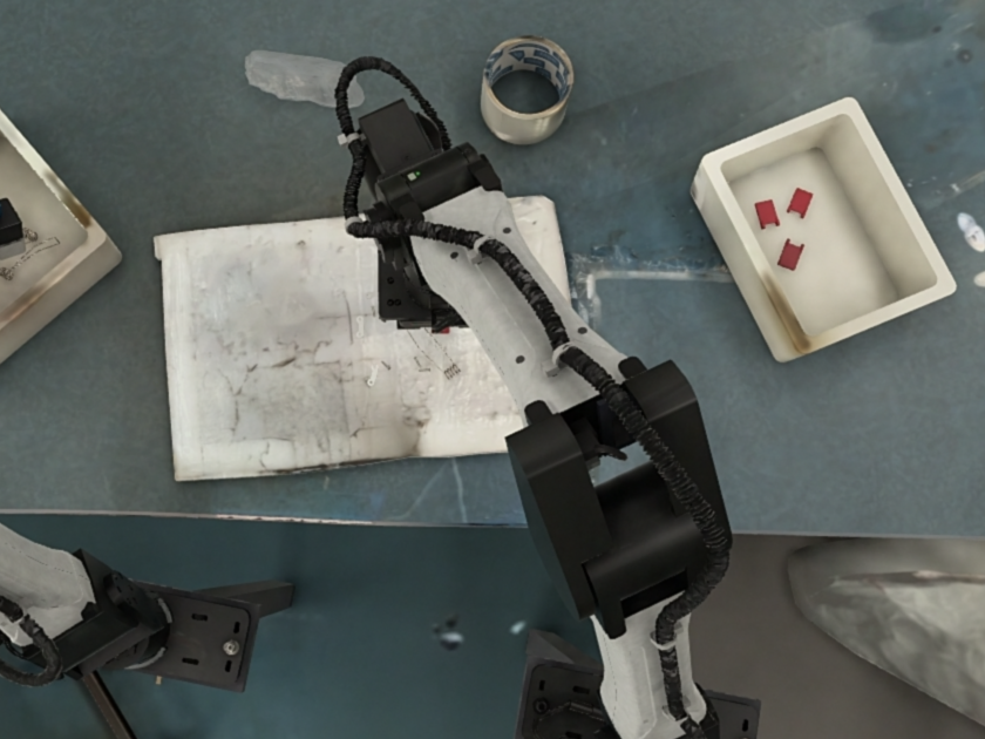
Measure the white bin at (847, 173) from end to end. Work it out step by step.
True span ≈ 20.3 cm
Edges: (768, 130), (869, 328)
Span in the image = √((869 − 768)² + (328 − 130)²) = 222 px
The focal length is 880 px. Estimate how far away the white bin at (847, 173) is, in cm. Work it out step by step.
Depth = focal length × true span ÷ span in the image = 880 × 20.3 ÷ 222 = 80.5 cm
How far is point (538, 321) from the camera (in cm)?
46.6
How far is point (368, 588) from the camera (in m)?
1.567
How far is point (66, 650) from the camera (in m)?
0.669
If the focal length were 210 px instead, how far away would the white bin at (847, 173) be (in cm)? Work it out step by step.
Depth = focal length × true span ÷ span in the image = 210 × 20.3 ÷ 222 = 19.2 cm
